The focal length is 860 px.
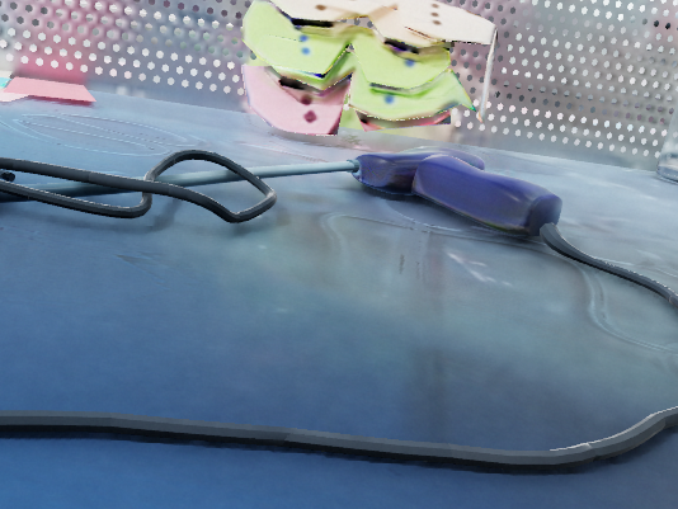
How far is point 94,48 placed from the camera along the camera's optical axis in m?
0.637

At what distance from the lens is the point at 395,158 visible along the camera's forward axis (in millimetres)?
445

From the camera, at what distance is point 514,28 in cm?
72.0

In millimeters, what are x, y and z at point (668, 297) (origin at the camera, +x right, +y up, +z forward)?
(126, -17, 346)

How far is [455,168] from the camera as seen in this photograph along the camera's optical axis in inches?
17.07

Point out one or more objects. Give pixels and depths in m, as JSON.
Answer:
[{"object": "cream paper craft", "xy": [451, 20], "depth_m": 0.598}, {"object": "green paper craft", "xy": [451, 93], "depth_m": 0.594}, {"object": "perforated metal screen", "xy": [475, 137], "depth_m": 0.737}]

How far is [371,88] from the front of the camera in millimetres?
585

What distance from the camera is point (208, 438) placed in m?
0.167

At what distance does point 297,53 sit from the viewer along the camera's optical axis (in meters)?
0.587

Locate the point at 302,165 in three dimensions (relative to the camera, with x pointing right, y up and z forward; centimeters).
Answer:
(-1.8, 4.3, 42.2)

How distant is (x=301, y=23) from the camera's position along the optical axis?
1.957 feet

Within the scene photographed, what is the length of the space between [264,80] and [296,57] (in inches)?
1.19
